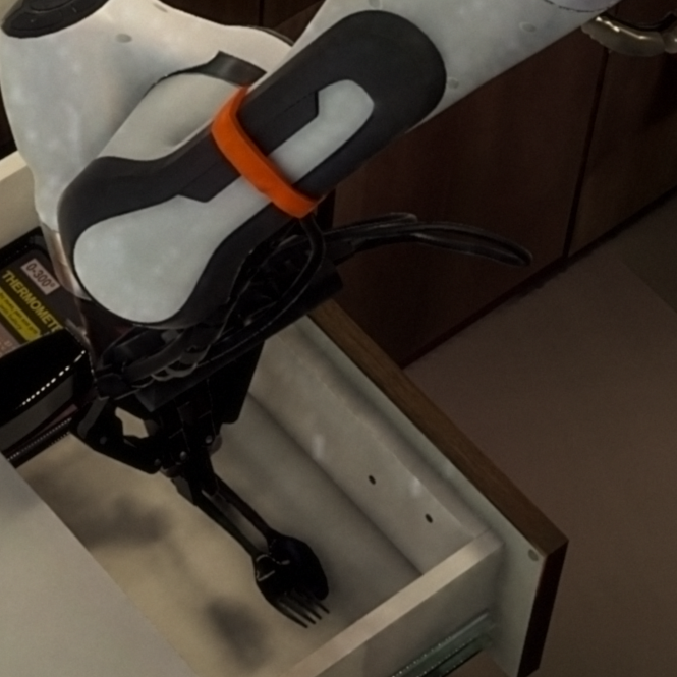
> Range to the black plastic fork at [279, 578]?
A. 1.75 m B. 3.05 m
A.
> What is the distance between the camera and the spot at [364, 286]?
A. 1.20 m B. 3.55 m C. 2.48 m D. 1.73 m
C.
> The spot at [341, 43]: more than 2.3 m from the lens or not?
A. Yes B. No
B.
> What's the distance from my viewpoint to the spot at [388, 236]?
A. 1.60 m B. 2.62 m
A.
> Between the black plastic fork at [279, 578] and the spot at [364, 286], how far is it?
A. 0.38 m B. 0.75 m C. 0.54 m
B.
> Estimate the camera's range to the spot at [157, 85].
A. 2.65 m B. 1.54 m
B.
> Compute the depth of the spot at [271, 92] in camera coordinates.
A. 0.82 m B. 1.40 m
B.
